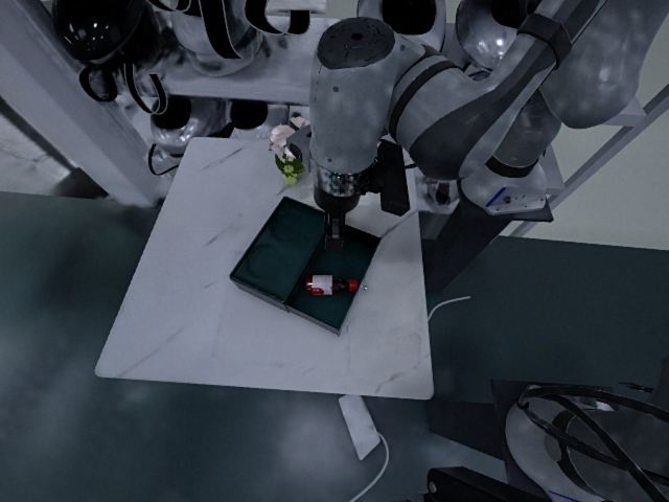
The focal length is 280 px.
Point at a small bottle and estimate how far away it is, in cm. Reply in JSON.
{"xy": [314, 287], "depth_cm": 63.2}
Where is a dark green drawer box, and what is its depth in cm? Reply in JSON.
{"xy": [261, 268], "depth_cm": 62.7}
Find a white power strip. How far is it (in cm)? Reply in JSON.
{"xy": [360, 428], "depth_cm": 113.0}
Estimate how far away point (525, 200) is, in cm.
75.7
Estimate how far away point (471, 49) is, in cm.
88.2
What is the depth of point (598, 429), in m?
0.151
